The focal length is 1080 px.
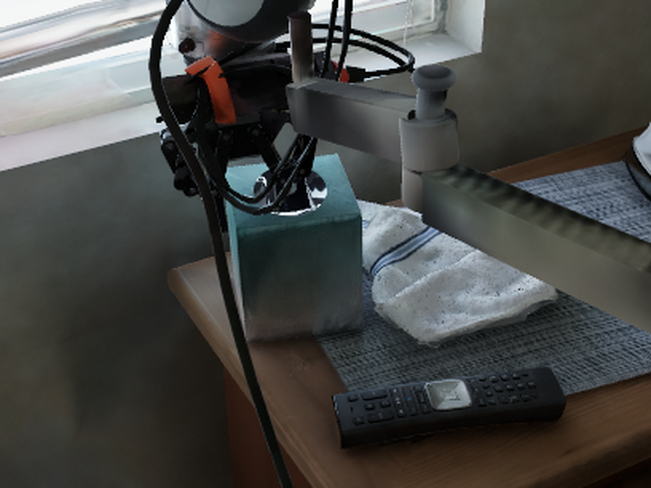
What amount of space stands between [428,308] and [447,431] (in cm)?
12.9

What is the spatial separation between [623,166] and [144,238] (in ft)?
1.815

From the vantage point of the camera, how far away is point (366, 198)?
1.302m

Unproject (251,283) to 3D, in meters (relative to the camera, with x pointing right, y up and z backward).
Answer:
(-0.066, -0.035, -0.964)

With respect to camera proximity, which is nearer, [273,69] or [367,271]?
[273,69]

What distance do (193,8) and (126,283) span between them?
1.753 feet

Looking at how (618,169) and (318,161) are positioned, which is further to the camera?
(618,169)

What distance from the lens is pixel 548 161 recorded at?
50.43 inches

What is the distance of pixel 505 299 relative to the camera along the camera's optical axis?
994mm

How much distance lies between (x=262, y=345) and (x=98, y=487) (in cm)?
44.4

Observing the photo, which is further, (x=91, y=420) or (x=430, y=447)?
(x=91, y=420)

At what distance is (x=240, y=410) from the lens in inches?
45.24

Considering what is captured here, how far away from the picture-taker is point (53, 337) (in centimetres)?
118.5

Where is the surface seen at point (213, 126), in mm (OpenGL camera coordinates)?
(-95, 99, -909)

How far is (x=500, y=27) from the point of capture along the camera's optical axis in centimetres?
127.1

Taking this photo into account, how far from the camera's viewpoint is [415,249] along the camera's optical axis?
3.526 feet

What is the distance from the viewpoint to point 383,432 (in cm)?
87.9
